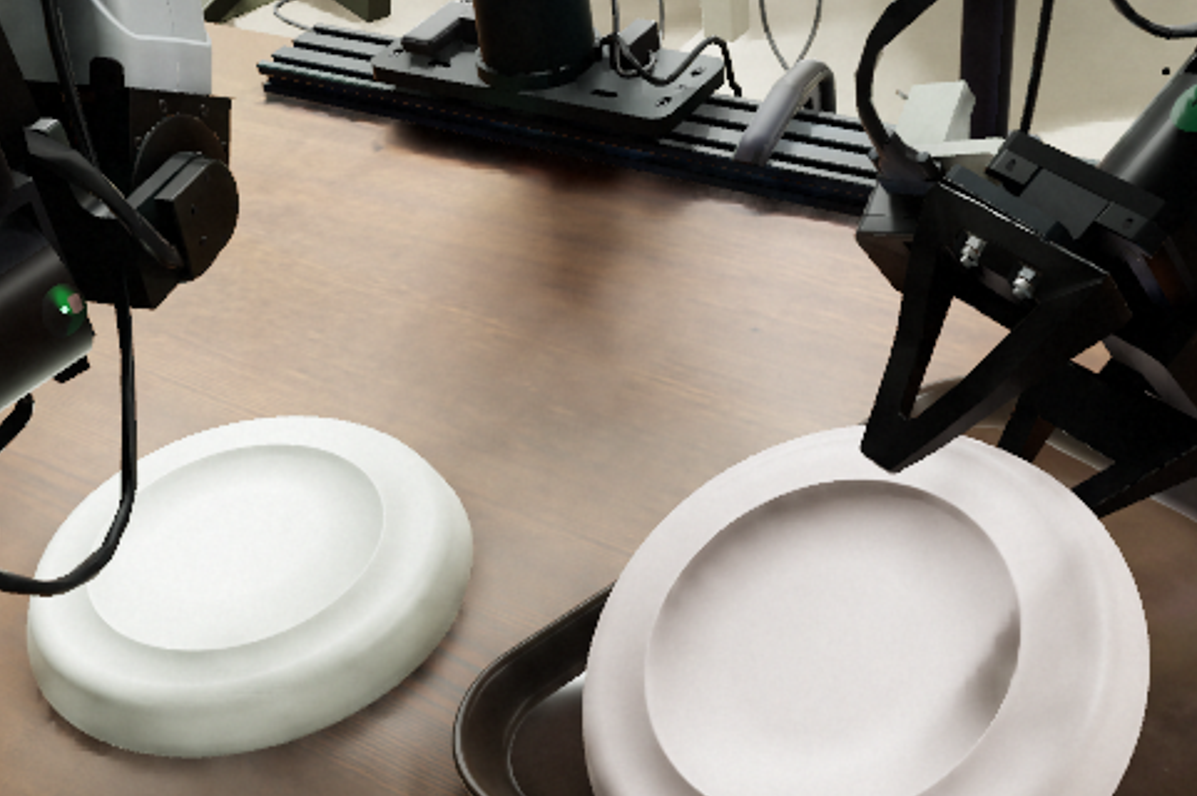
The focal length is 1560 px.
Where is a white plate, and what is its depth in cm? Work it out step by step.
Position in the image: (946, 670)
Opposite edges: (584, 689), (1146, 689)
Size in the image = 1146 - 584 = 562 px
Actual size ≈ 17.4 cm
Depth = focal length · actual size / size in the image = 1560 · 17.4 / 562 = 48.3 cm
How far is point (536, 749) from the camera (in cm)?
54.9
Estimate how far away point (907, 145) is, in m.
0.503
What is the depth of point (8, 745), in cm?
59.2
